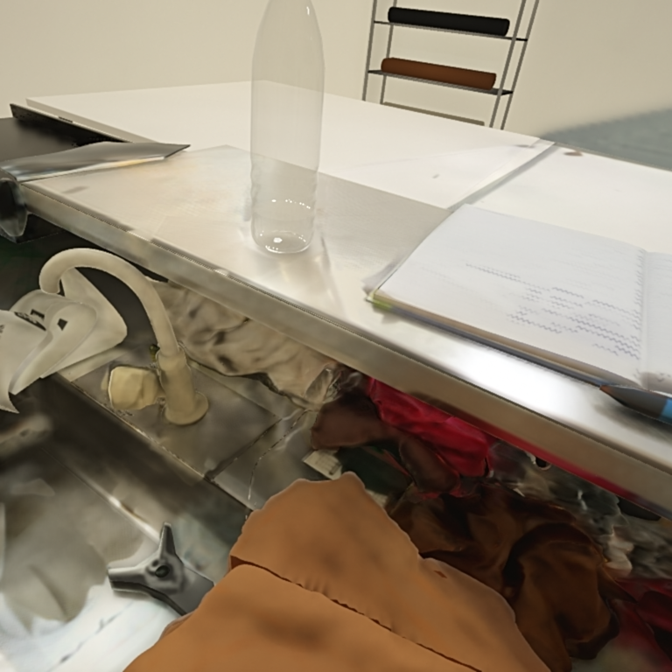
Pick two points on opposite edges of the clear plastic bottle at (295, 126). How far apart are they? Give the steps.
Real size ≈ 5.9 cm
Edge pixels: (250, 125), (321, 127)
Apparent size = √((321 − 250)² + (127 − 125)²) = 71 px
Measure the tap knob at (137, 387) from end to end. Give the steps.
Real size ≈ 5.6 cm
Edge pixels: (108, 389), (161, 386)
Apparent size = √((161 − 108)² + (389 − 386)²) = 53 px
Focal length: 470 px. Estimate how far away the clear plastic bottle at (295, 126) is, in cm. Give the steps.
Depth = focal length × real size / apparent size = 470 × 5.9 / 71 = 39.1 cm
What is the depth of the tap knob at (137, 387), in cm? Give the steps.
Depth = focal length × real size / apparent size = 470 × 5.6 / 53 = 49.7 cm
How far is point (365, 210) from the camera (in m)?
0.563
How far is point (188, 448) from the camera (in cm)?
53.4
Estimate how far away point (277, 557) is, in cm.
29.8
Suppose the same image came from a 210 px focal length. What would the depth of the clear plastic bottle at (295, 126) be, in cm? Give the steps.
Depth = focal length × real size / apparent size = 210 × 5.9 / 71 = 17.5 cm
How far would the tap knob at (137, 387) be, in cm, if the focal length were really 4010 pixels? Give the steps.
Depth = focal length × real size / apparent size = 4010 × 5.6 / 53 = 423.7 cm
